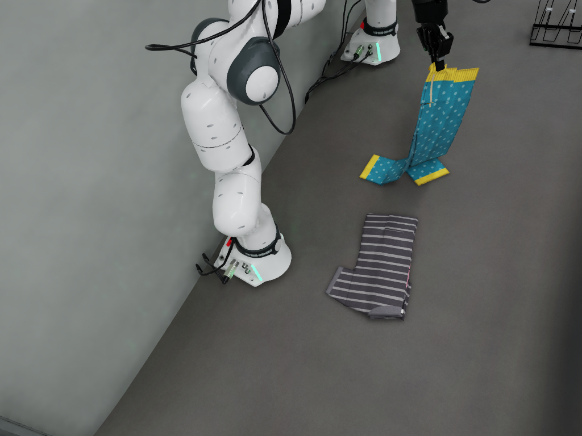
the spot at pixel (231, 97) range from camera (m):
0.91
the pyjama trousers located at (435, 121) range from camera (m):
1.25
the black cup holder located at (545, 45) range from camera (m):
1.77
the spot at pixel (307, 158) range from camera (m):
1.64
